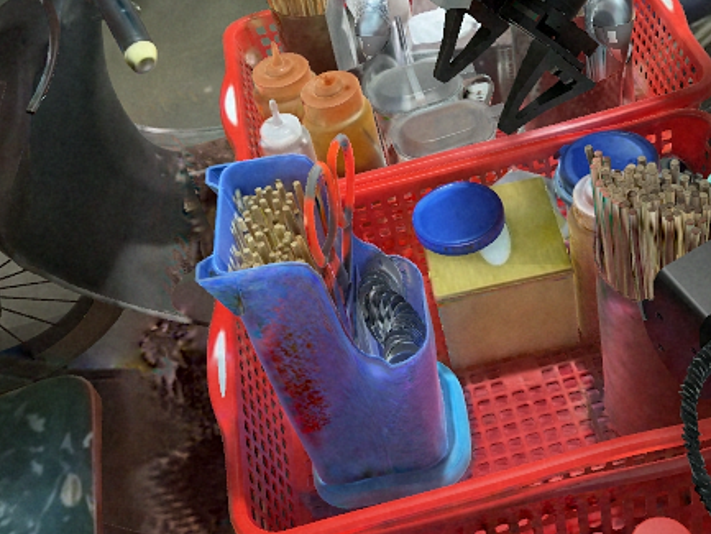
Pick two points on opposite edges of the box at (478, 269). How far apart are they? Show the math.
Physical size ~ 11.8 cm
Opposite edges: (430, 281), (567, 250)
Size in the image = sqrt((567 - 430)**2 + (281 - 250)**2) = 140 px
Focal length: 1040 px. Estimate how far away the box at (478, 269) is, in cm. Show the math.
Depth = focal length * physical size / size in the image = 1040 * 11.8 / 140 = 87.7 cm
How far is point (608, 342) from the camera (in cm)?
77.3
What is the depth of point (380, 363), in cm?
72.7
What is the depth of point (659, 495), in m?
0.798
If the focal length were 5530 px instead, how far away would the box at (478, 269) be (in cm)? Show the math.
Depth = focal length * physical size / size in the image = 5530 * 11.8 / 140 = 466.1 cm
